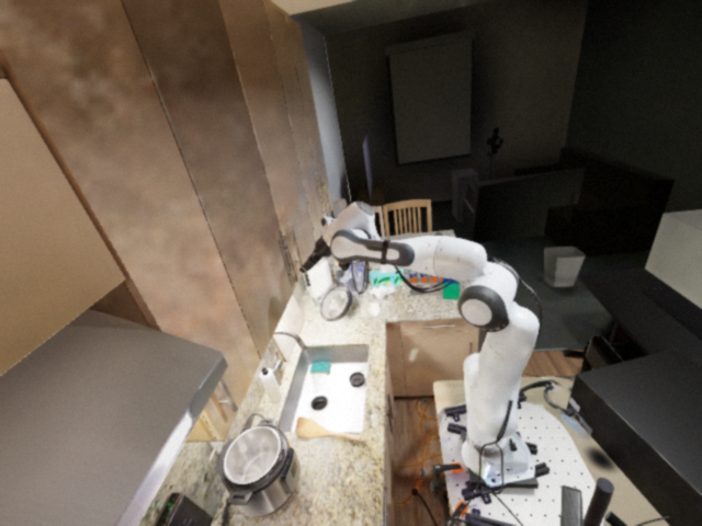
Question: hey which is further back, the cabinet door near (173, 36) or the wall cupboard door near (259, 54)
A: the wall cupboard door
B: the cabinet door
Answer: A: the wall cupboard door

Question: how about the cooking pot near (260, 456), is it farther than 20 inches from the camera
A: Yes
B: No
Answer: A: Yes

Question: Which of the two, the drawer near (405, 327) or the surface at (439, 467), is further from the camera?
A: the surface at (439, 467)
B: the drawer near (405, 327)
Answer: B: the drawer near (405, 327)

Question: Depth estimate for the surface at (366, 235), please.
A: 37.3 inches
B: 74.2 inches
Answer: A: 37.3 inches

